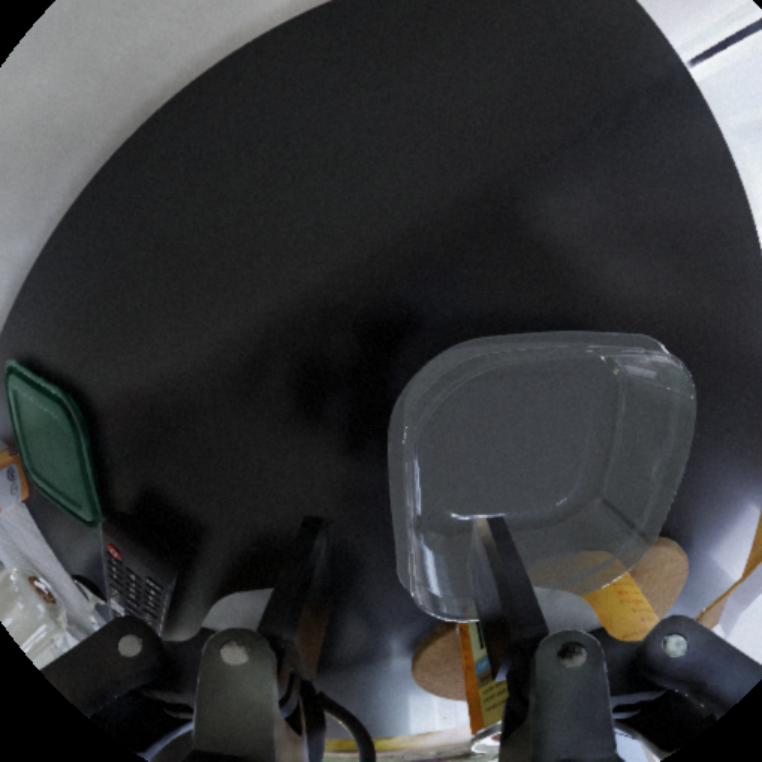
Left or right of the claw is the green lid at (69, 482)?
Left
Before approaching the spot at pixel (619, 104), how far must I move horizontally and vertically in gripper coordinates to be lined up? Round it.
8 cm to the right and 14 cm up
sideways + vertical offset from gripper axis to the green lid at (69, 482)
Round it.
18 cm to the left and 3 cm down
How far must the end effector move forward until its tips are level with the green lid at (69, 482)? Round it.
2 cm
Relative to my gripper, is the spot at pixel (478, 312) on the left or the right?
Right
